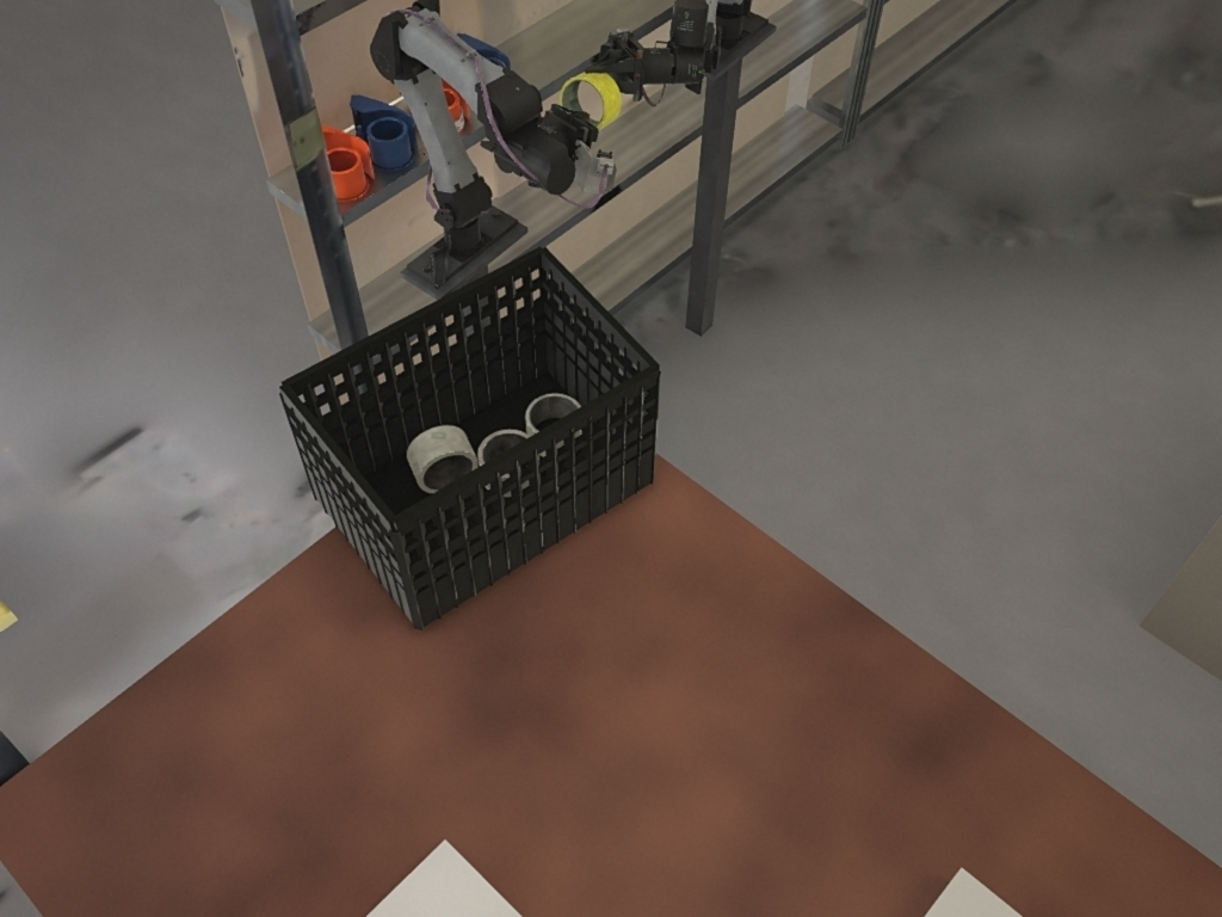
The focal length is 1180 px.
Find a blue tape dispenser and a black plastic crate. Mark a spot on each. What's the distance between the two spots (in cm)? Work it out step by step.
Blue tape dispenser: pixel (389, 145), depth: about 216.0 cm
Black plastic crate: pixel (495, 393), depth: about 192.5 cm
Offset across the image: about 51.5 cm
Depth offset = 216.0 - 192.5 = 23.5 cm
Distance = sqrt(offset across the image^2 + depth offset^2) = sqrt(51.5^2 + 23.5^2) = 56.6 cm
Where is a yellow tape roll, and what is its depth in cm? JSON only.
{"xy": [612, 102], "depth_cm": 185.6}
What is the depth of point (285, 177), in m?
2.191
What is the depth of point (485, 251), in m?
2.078
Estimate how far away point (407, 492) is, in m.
1.827
